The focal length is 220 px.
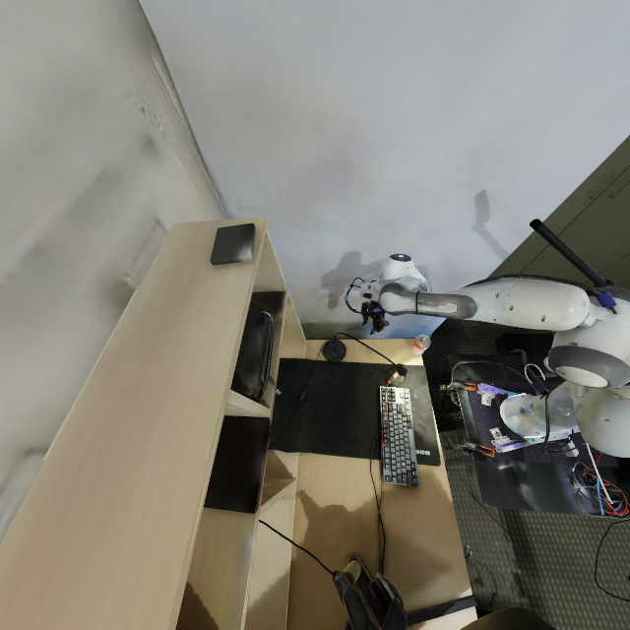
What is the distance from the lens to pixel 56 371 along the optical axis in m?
0.37

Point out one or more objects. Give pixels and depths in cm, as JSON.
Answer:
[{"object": "black reading light", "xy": [334, 349], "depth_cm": 112.2}, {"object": "black desk mat", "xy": [343, 391], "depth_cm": 105.6}]

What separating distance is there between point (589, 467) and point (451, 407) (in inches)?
33.21

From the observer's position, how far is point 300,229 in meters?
1.00

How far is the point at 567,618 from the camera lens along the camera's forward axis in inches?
44.74

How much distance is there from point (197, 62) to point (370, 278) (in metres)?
1.03

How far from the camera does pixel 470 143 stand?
2.343 feet

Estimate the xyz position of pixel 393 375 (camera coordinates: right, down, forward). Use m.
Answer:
(0.360, 0.279, 1.035)

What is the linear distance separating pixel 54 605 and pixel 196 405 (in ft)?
0.76

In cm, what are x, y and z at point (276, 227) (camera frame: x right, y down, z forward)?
(-17.2, -38.5, 99.3)

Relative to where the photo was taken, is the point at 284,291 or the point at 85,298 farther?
the point at 284,291

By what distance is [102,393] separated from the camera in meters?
0.36

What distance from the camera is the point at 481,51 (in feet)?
1.80

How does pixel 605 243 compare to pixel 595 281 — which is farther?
pixel 605 243

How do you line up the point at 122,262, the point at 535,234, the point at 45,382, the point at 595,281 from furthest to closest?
1. the point at 535,234
2. the point at 595,281
3. the point at 122,262
4. the point at 45,382

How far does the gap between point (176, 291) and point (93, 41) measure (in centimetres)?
51.0

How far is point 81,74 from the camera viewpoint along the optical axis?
16.43 inches

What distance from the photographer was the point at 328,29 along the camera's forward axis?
521 millimetres
